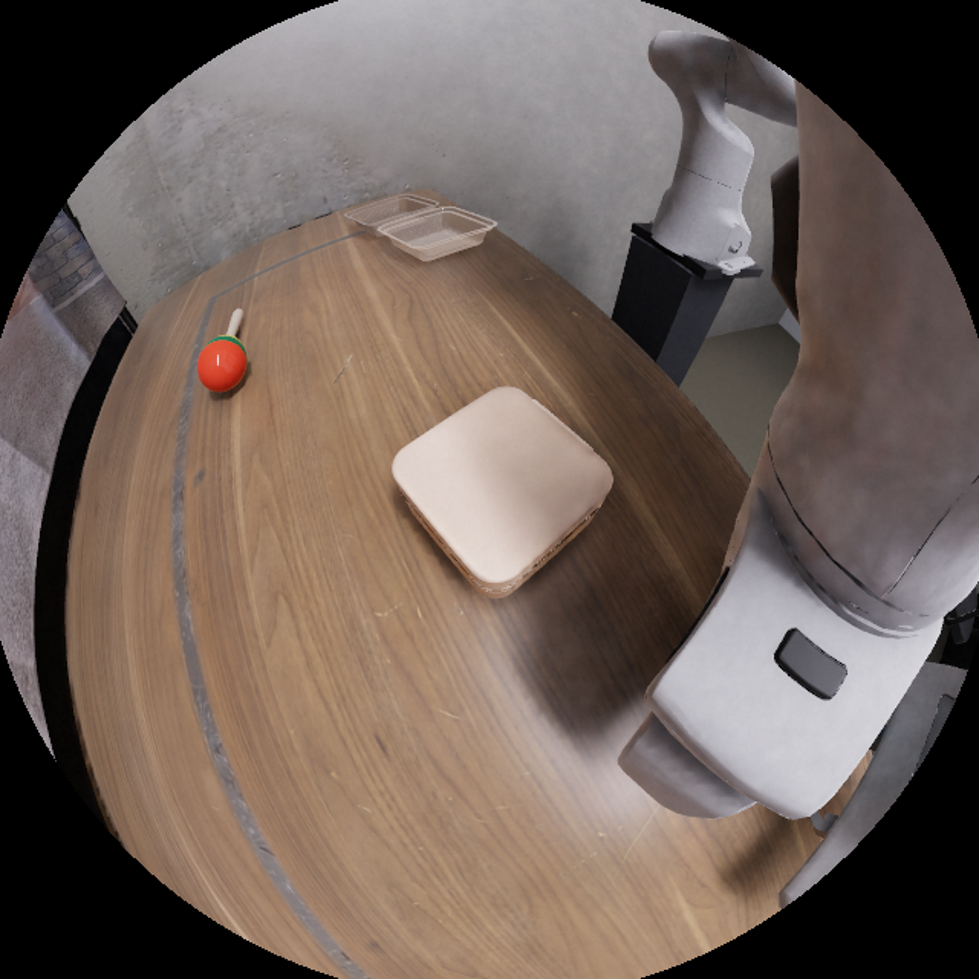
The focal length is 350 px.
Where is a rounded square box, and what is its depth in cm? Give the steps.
Position in the image: (530, 468)
Endpoints: (446, 418), (561, 549)
Size in the image = √((561 − 446)² + (549 − 418)²) = 174 px
True size ≈ 10.0 cm
Depth = focal length × true size ÷ size in the image = 350 × 10.0 ÷ 174 = 20.1 cm
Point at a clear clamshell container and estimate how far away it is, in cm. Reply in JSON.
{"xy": [403, 217], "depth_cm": 41.8}
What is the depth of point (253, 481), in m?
0.25
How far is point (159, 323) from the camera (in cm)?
41.6
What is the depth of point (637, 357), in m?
0.30
